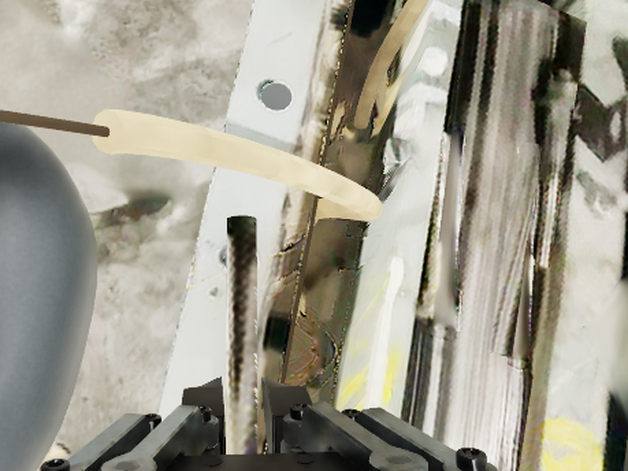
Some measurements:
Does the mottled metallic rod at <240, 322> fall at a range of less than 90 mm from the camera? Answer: no
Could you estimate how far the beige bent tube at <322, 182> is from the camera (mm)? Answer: 220 mm
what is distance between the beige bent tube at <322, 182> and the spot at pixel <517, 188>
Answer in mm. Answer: 199 mm
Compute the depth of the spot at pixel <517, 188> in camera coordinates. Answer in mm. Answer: 381 mm
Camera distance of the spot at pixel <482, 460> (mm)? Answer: 116 mm
